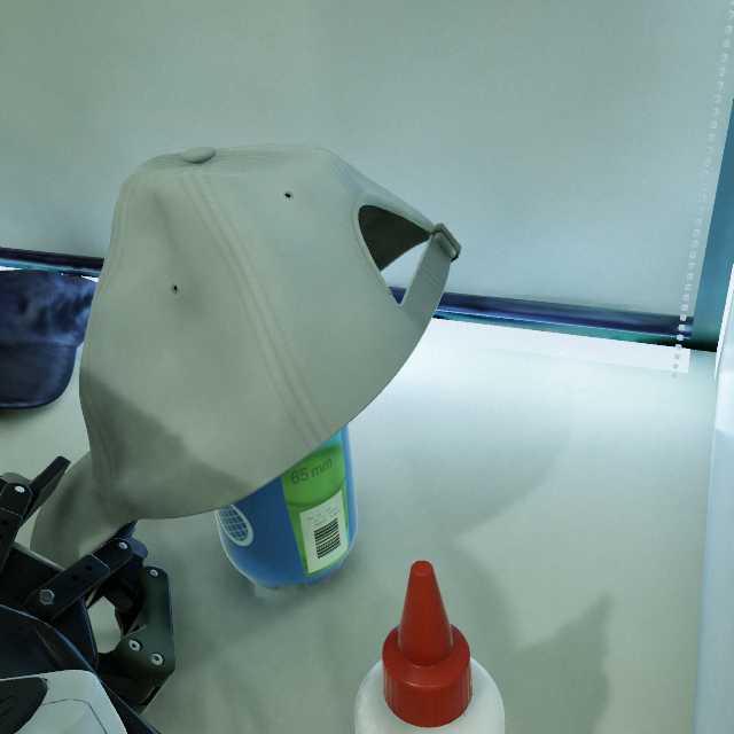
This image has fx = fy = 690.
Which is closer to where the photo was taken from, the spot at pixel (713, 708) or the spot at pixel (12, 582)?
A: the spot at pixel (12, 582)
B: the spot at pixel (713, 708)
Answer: B: the spot at pixel (713, 708)
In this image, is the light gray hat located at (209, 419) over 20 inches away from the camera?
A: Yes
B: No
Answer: B: No
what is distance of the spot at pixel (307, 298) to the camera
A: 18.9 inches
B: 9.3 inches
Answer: B: 9.3 inches
